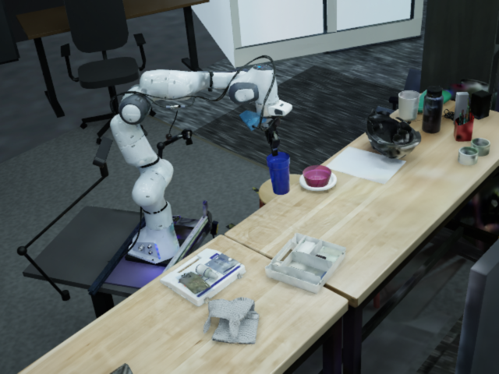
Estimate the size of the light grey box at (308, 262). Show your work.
Real size ≈ 20.9 cm
Edge pixels: (278, 252), (333, 271)
Size in pixels = √((333 − 278)² + (271 − 252)²) = 58 px
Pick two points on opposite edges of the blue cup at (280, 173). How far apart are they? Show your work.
Real size ≈ 7.4 cm
Edge pixels: (269, 173), (289, 173)
Size in pixels = 289 − 269 = 20 px
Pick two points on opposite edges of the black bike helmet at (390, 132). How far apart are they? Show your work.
Real size ≈ 17.3 cm
Edge pixels: (378, 151), (400, 118)
Size in pixels = √((400 − 378)² + (151 − 118)²) = 40 px
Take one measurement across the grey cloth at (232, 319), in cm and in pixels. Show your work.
Real size ≈ 15.6 cm
Edge pixels: (208, 316), (257, 323)
Size in pixels = √((257 − 208)² + (323 − 316)²) = 49 px
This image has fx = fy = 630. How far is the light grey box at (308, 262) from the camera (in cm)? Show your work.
Depth = focal length × real size / size in pixels = 630 × 20.9 / 58 = 227.0 cm
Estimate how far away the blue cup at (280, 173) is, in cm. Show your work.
Depth = focal length × real size / size in pixels = 630 × 7.4 / 20 = 233.1 cm
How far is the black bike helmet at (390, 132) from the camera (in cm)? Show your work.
Depth = focal length × real size / size in pixels = 630 × 17.3 / 40 = 272.5 cm
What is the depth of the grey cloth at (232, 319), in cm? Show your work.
Depth = focal length × real size / size in pixels = 630 × 15.6 / 49 = 200.6 cm
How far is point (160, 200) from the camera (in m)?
2.441
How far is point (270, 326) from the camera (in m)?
1.977
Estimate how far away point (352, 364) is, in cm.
224.7
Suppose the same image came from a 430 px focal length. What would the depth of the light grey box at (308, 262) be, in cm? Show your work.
Depth = focal length × real size / size in pixels = 430 × 20.9 / 58 = 154.9 cm
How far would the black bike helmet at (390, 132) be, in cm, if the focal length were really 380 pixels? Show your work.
Depth = focal length × real size / size in pixels = 380 × 17.3 / 40 = 164.3 cm
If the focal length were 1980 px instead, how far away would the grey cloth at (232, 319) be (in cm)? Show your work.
Depth = focal length × real size / size in pixels = 1980 × 15.6 / 49 = 630.4 cm
